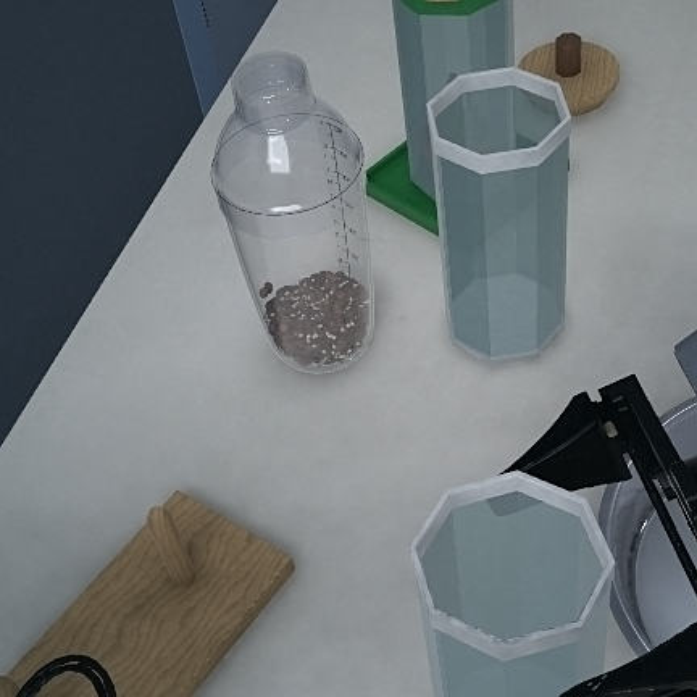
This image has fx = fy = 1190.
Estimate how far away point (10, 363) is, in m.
1.434
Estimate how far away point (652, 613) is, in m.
0.661
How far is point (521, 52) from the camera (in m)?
1.015
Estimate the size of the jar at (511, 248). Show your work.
Actual size ~ 19.3 cm
Endpoints: (494, 69), (522, 361)
Size in pixels = sqrt((522 - 494)**2 + (361 - 69)**2) = 293 px
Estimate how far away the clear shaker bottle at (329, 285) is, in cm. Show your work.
Actual size ~ 7.8 cm
Endpoints: (253, 301), (372, 277)
Size in pixels = sqrt((372 - 253)**2 + (301 - 277)**2) = 121 px
Depth = focal length * actual size / size in pixels = 1190 * 7.8 / 121 = 76.7 cm
